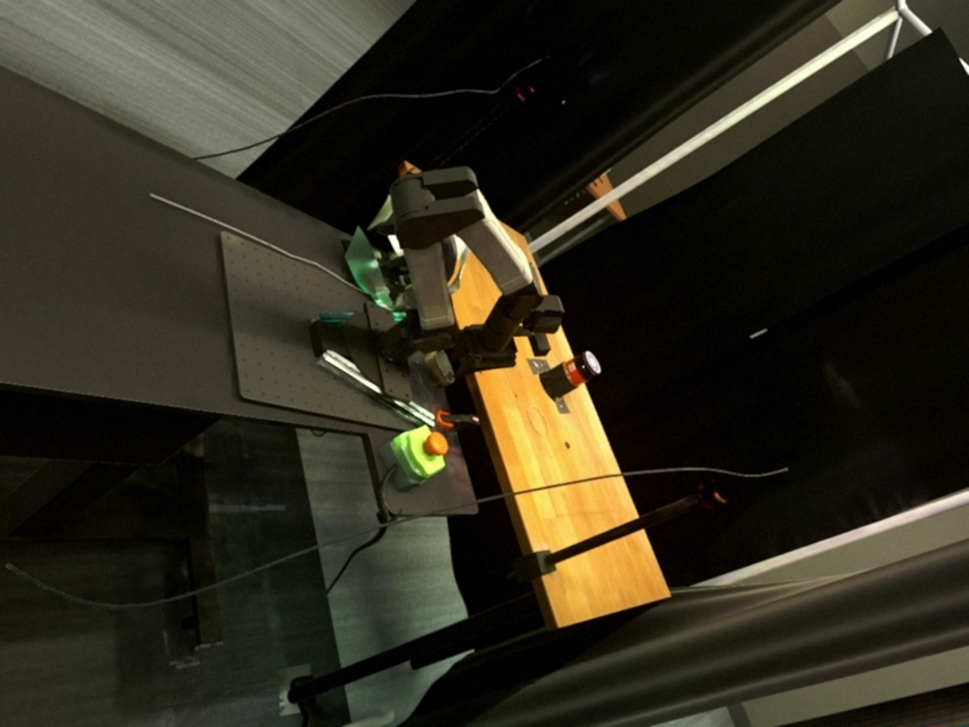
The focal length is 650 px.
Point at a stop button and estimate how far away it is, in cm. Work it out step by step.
Location: (418, 451)
Edge pixels: (397, 466), (445, 439)
Apparent span = sqrt((445 - 397)**2 + (466 - 439)**2) = 55 px
Actual span ~ 9.1 cm
Depth = focal length * actual span / apparent span = 650 * 9.1 / 55 = 107.5 cm
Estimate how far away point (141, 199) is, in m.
0.954
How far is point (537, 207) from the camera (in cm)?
221.1
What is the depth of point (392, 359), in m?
1.152
